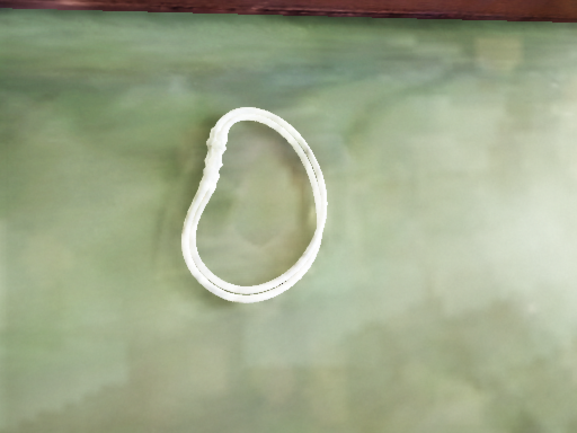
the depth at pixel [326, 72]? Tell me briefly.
About 17.0 cm from the camera.
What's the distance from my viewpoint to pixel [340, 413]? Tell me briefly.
13.1 cm from the camera.
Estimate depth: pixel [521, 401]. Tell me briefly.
Close to 15.1 cm.
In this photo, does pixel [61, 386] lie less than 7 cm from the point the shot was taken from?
no
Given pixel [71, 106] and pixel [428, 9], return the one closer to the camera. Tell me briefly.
Pixel [71, 106] is nearer.
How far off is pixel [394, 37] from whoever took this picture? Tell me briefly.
About 18.8 cm.
